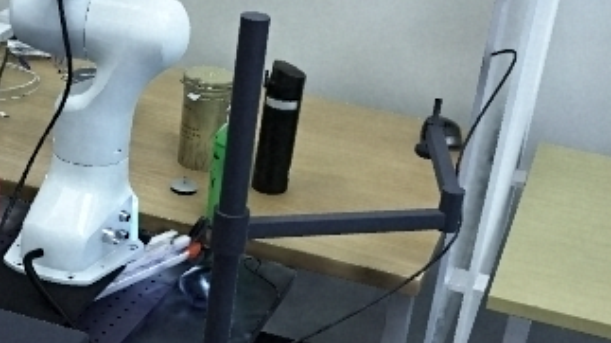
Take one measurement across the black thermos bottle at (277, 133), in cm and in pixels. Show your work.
True span ≈ 17.5 cm
Opposite edges: (268, 194), (283, 98)
Span in the image = √((283 - 268)² + (194 - 98)²) = 97 px
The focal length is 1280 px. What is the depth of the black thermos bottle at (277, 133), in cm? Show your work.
Distance = focal length · true span / span in the image = 1280 · 17.5 / 97 = 230.9 cm
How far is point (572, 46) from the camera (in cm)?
259.4
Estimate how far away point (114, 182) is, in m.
1.827
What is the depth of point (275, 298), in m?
1.923
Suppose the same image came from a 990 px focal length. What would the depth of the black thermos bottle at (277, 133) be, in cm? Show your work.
Distance = focal length · true span / span in the image = 990 · 17.5 / 97 = 178.6 cm
